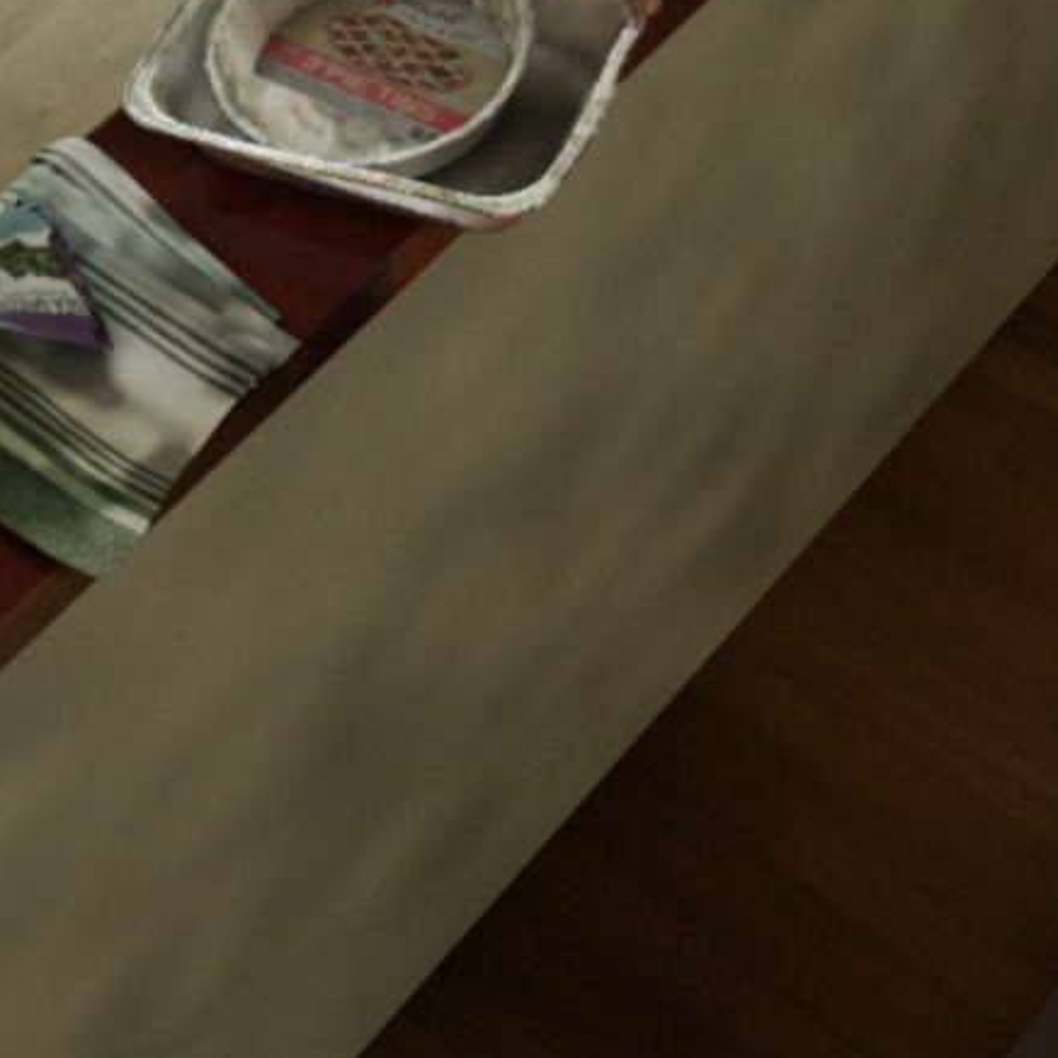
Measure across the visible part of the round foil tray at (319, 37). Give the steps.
Real span: about 23.0 cm
Edge pixels: (216, 6), (521, 73)
Span in pixels = sqrt((521 - 216)^2 + (73 - 6)^2) = 312 px
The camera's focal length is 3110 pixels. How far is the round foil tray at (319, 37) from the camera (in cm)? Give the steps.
Depth = focal length * real span / span in pixels = 3110 * 23.0 / 312 = 229.3 cm
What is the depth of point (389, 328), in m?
2.269
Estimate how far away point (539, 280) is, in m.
2.437
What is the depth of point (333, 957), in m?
2.746
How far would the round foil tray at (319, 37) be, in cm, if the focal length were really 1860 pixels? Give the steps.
Depth = focal length * real span / span in pixels = 1860 * 23.0 / 312 = 137.1 cm
